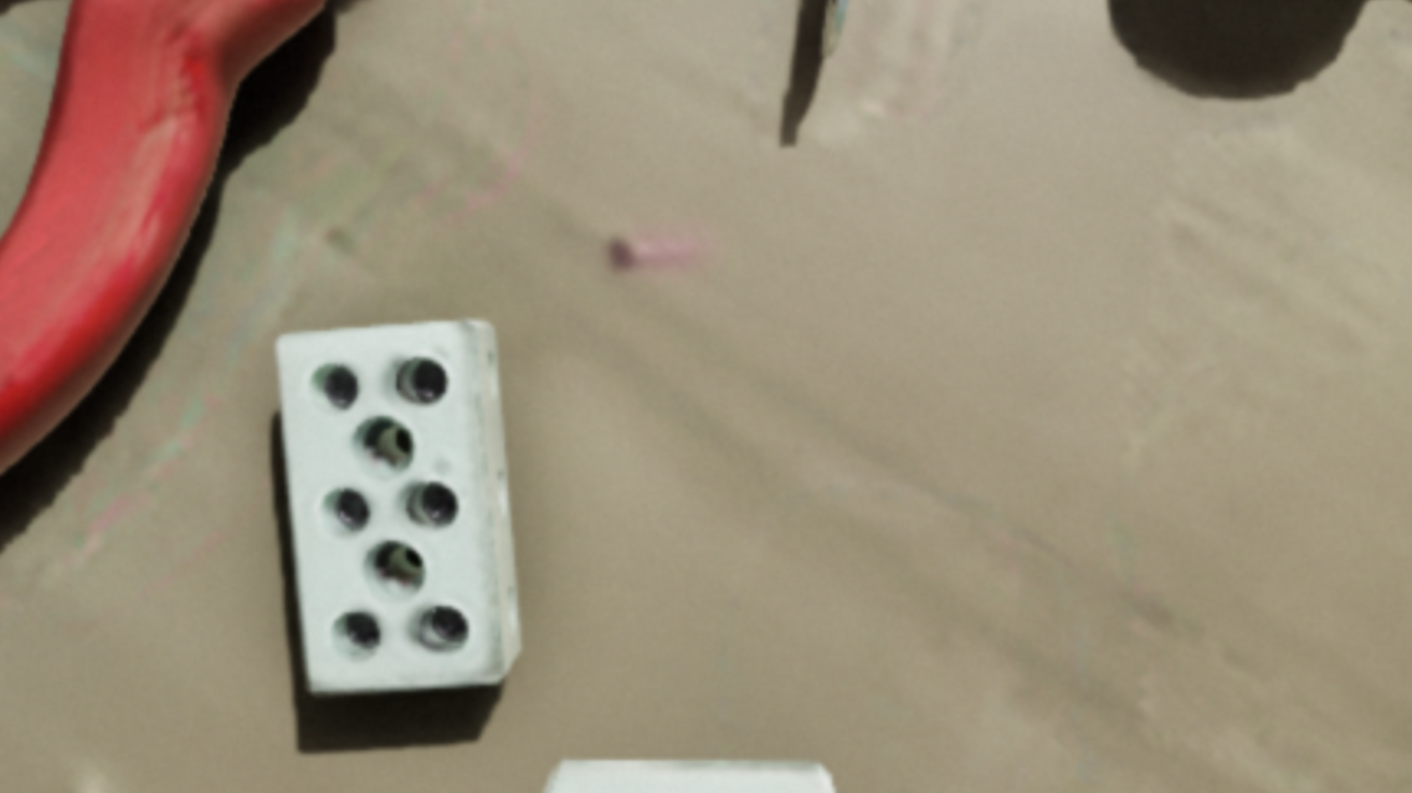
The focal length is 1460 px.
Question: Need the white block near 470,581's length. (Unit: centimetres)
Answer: 3.7

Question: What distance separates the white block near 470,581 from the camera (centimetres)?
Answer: 14.9

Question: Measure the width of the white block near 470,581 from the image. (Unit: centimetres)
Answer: 2.4

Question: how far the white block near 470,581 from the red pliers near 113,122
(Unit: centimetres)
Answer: 5.7

